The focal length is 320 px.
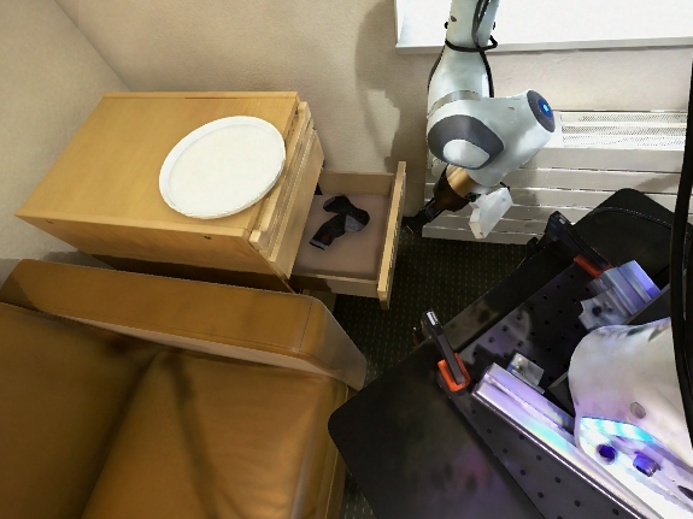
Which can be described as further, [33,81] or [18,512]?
[33,81]

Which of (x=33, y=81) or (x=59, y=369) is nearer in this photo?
(x=59, y=369)

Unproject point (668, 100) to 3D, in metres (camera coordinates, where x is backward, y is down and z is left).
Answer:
(-0.684, -0.352, -0.718)

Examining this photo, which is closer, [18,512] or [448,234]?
[18,512]

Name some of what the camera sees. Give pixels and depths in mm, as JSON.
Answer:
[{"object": "dark grey socks", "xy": [359, 219], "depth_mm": 910}, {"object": "white plate", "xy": [199, 172], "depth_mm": 672}]

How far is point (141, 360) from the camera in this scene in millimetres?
794

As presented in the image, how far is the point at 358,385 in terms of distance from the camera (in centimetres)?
96.5

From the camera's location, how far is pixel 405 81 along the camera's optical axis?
779 mm

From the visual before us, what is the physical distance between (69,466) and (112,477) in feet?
0.28

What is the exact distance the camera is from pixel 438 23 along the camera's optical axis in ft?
2.35

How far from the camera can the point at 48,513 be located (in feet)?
2.10

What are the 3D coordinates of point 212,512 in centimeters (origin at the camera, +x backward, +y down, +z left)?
(-62.3, 49.7, 25.8)

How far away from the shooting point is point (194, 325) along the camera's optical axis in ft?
1.85

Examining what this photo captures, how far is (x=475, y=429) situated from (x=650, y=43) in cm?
78.0

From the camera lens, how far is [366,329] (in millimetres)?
1199

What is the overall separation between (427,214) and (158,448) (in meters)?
0.76

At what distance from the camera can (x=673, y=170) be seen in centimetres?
69.7

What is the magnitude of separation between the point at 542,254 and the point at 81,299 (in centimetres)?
83.0
